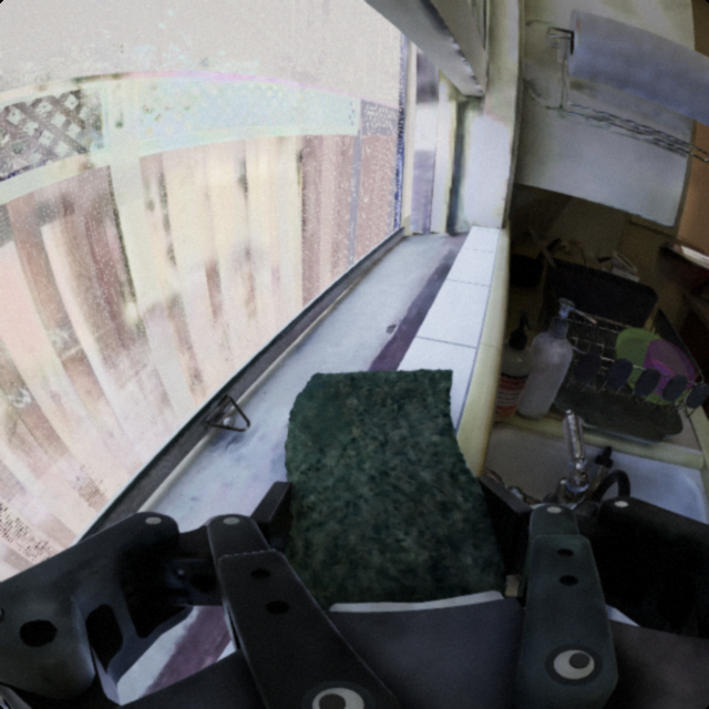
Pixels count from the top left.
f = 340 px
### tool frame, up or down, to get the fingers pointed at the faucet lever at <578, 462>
down

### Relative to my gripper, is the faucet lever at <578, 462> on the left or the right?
right

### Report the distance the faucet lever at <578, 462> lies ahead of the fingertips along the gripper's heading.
~105 mm

